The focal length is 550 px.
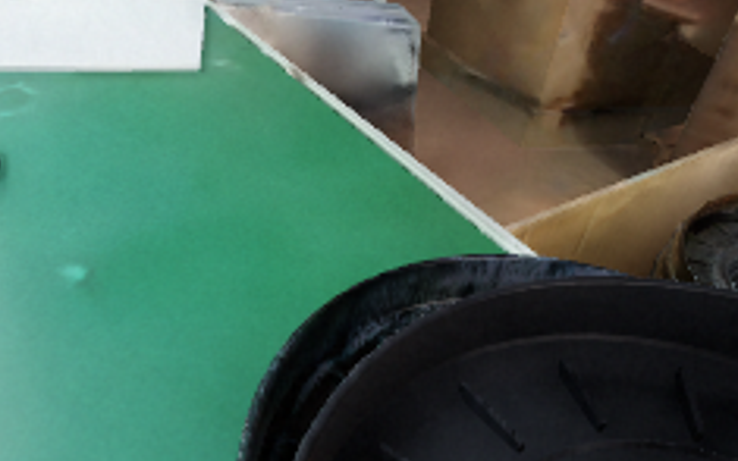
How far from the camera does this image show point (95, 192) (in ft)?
0.85

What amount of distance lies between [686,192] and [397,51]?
1.124ft

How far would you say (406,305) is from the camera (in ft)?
0.54

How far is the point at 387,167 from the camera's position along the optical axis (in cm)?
30.5

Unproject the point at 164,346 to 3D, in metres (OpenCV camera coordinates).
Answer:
(-0.074, 0.041, 0.183)

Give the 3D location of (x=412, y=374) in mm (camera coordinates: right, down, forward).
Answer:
(7, 29, 112)

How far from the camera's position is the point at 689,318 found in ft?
0.41

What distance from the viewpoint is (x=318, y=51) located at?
0.70 meters

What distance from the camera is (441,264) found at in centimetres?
16.0

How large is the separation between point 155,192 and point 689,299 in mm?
225

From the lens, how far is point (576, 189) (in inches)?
71.75

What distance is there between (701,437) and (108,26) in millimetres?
517

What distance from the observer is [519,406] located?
0.387 feet

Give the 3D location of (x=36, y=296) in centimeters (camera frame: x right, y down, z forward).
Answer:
(-13.2, 2.6, 19.6)

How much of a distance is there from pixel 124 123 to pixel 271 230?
0.487 feet

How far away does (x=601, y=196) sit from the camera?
1.331 ft

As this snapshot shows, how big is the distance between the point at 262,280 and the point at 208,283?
0.02 meters

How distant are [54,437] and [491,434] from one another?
0.412 ft
